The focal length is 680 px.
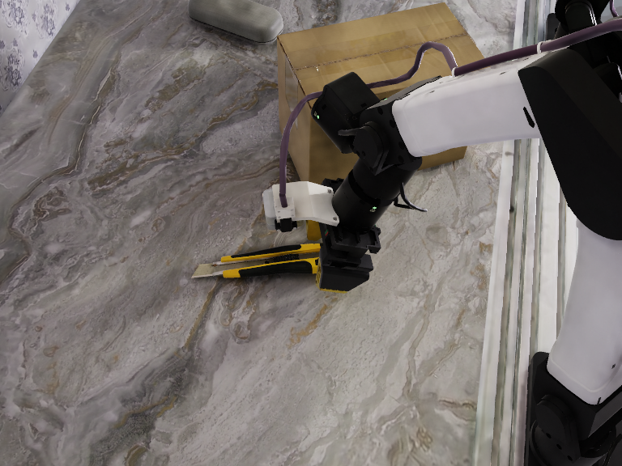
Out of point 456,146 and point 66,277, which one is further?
point 66,277

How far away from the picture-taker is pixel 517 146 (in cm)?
100.0

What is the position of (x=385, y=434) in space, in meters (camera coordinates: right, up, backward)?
(0.079, -0.214, -0.726)

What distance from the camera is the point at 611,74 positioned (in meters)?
0.46

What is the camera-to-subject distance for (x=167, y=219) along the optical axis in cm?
87.8

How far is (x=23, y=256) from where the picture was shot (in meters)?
0.84

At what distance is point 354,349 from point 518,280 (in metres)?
0.24

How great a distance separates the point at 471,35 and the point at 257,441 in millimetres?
731

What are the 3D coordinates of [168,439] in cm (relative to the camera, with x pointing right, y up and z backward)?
(-15.0, -21.7, -71.7)

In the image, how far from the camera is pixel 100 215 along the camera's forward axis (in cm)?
87.9

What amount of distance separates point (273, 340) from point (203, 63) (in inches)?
18.87

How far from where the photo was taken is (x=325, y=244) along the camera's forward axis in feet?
2.45

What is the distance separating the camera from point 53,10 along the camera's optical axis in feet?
3.46

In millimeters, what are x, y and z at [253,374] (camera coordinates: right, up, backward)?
(-64, -158, -761)

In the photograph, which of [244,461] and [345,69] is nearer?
[244,461]

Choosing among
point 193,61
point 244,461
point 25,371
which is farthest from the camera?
point 193,61

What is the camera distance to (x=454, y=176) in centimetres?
93.1

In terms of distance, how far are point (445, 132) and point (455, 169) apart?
0.38 meters

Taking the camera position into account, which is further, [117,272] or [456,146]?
[117,272]

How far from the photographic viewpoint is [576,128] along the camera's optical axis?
41.9cm

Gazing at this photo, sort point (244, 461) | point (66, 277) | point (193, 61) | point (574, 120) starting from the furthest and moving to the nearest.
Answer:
point (193, 61)
point (66, 277)
point (244, 461)
point (574, 120)

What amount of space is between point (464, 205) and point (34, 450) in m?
0.59

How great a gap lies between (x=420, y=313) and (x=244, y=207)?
0.871 ft
